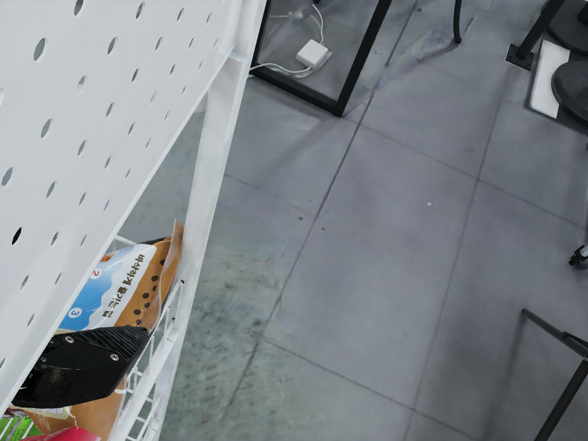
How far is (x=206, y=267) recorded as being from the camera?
1694mm

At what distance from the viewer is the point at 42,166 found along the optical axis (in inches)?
6.61

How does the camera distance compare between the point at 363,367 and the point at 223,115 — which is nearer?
the point at 223,115

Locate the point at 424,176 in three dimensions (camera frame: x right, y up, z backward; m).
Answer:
(0.385, 0.130, -2.021)

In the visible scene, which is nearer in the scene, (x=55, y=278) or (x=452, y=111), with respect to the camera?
(x=55, y=278)

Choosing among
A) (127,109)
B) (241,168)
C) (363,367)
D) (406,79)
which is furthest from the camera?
(406,79)

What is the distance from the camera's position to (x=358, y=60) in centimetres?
188.4

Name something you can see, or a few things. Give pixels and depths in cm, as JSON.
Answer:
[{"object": "white charger", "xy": [319, 52], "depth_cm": 216.9}]

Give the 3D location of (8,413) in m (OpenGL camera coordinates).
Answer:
(-0.190, -0.129, -0.457)

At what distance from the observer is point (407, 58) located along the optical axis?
2.291 m

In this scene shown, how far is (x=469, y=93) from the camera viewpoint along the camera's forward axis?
2.265m

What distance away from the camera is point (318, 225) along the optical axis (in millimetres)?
1839

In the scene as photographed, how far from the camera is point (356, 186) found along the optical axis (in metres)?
1.942

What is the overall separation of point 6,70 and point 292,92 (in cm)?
197.6

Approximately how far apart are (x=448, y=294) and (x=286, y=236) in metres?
0.455

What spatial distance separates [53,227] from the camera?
195 mm

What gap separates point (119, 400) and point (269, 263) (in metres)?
1.315

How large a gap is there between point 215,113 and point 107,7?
210 mm
